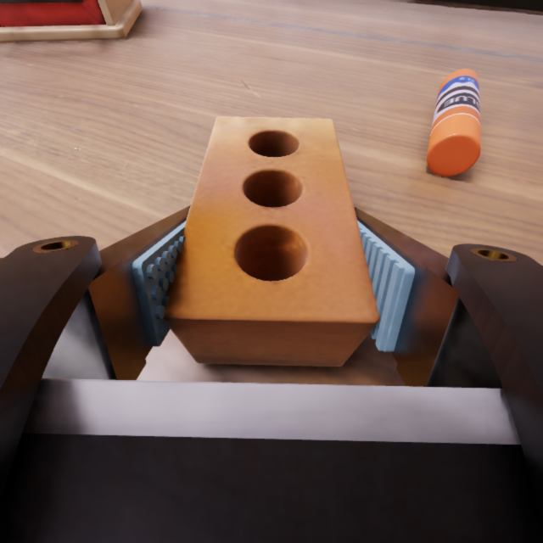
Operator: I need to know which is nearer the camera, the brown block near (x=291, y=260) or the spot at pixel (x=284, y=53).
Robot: The brown block near (x=291, y=260)
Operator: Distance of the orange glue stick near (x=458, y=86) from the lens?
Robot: Roughly 0.178 m
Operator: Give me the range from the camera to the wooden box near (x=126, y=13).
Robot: Roughly 0.335 m
